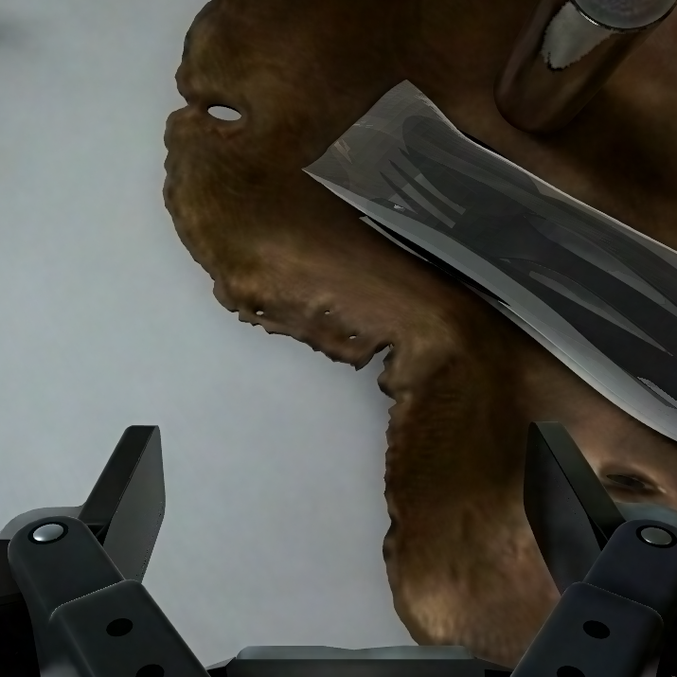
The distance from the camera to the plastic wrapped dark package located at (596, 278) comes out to 22 centimeters.
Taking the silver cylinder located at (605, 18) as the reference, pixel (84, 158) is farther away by 8 centimeters.
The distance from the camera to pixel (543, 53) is 23 centimeters.
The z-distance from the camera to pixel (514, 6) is 29 centimeters.
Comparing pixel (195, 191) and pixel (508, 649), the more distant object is pixel (195, 191).
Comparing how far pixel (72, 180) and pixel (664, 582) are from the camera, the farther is pixel (72, 180).
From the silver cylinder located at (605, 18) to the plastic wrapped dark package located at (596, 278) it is 7 centimeters.
